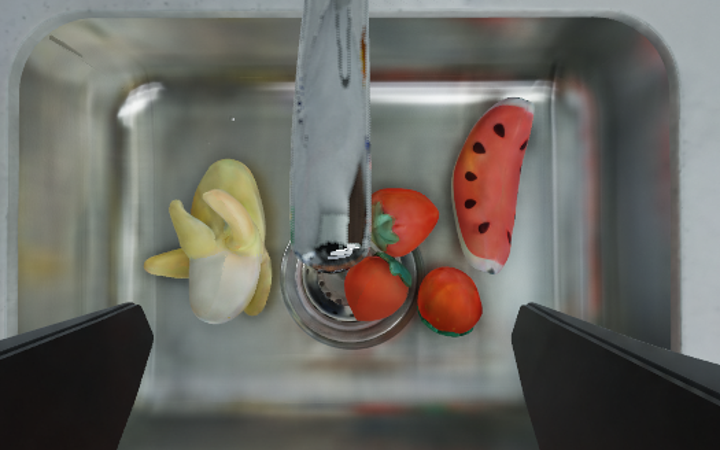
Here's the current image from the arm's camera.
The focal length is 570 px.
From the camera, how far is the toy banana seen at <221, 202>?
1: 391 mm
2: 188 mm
1
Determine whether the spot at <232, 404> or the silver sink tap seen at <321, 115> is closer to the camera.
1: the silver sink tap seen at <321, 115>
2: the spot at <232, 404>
1
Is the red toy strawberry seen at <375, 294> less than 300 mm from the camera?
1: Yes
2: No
2
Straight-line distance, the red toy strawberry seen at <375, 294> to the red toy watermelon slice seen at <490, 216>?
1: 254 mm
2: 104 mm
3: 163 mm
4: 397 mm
2
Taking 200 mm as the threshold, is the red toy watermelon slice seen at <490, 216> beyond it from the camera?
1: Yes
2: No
1
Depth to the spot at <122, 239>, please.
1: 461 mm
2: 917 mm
1
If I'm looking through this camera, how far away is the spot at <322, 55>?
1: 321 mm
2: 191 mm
2
